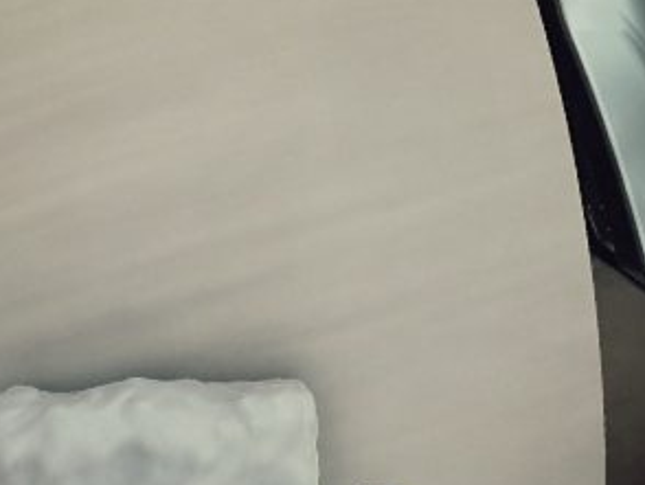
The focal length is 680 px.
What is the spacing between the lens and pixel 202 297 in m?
0.211

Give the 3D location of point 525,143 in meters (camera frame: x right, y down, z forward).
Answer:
(0.071, -0.034, 0.229)

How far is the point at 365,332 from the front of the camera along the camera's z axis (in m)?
0.225

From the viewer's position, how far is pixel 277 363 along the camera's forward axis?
21.9cm

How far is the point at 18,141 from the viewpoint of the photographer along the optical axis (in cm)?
19.2

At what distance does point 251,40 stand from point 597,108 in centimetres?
37.8

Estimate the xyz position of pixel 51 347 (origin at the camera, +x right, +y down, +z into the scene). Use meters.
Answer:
(-0.086, 0.034, 0.203)

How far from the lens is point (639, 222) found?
1.684ft

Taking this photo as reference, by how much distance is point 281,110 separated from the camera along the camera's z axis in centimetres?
20.9

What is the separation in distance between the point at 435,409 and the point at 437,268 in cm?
5.0

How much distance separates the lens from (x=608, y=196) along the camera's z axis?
532 millimetres

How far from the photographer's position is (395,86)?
21.6 centimetres

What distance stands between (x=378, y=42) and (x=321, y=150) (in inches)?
1.58

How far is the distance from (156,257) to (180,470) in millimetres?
66

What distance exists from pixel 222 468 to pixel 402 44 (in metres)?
0.143

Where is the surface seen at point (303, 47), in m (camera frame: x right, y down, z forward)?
(-0.004, -0.061, 0.208)

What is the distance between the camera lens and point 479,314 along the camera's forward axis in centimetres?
23.3
